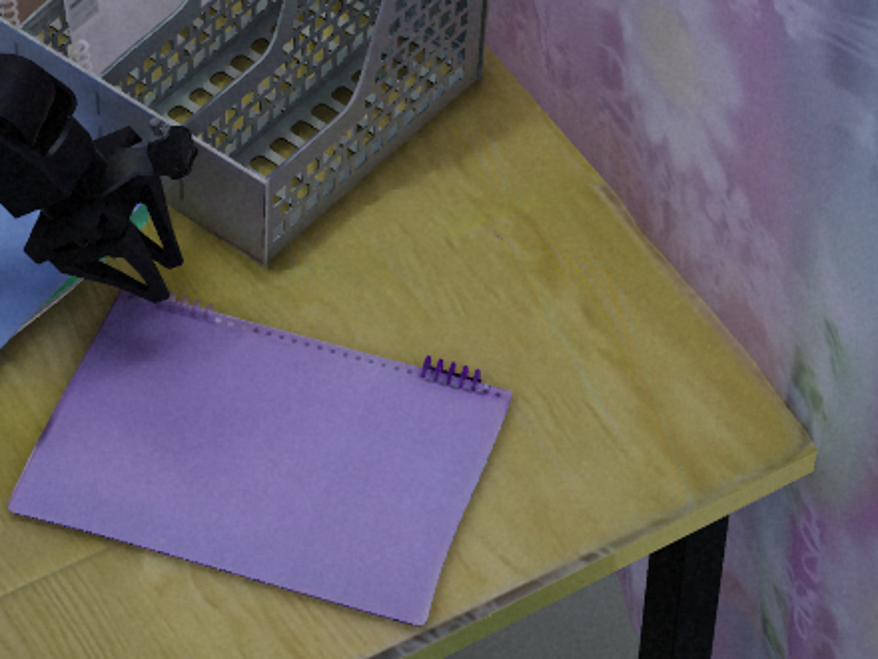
the purple spiral binder at pixel column 230, row 444 long side: 0.3 m.
sensor-to-purple spiral binder at pixel column 230, row 444 distance: 2.7 m.
